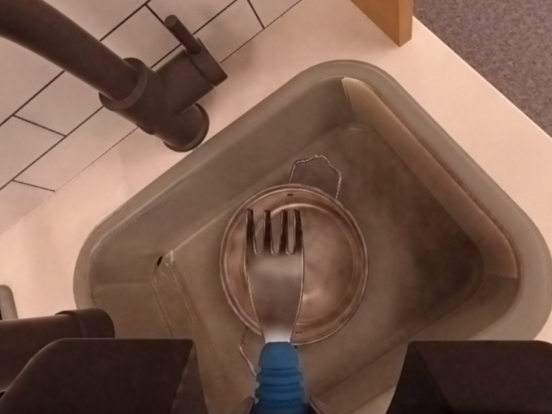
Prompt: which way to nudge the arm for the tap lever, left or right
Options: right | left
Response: left

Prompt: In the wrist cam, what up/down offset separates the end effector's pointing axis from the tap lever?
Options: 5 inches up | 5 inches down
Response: 5 inches up

